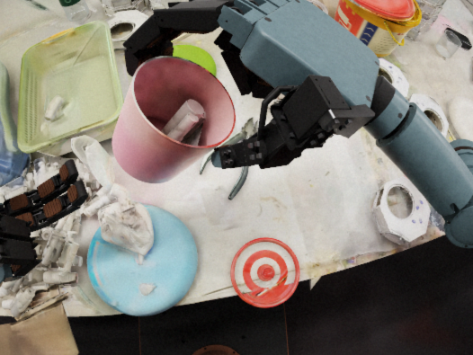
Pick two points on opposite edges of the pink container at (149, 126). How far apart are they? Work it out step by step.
Physical size ≈ 12.5 cm
Opposite edges: (113, 153), (216, 78)
Apparent size = √((216 - 113)² + (153 - 78)²) = 127 px
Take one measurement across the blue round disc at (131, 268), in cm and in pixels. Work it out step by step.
Physical size ≈ 18.1 cm
Opposite edges: (92, 286), (194, 240)
Apparent size = √((194 - 92)² + (286 - 240)²) = 112 px
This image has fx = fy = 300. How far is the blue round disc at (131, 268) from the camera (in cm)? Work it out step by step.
Distance from the camera = focal length × physical size / apparent size = 300 × 18.1 / 112 = 48.5 cm
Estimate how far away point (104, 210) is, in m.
0.462
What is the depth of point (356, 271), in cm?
116.2
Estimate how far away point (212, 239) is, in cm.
48.9
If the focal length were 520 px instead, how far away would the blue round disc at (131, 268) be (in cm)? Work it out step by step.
Distance from the camera = focal length × physical size / apparent size = 520 × 18.1 / 112 = 84.0 cm
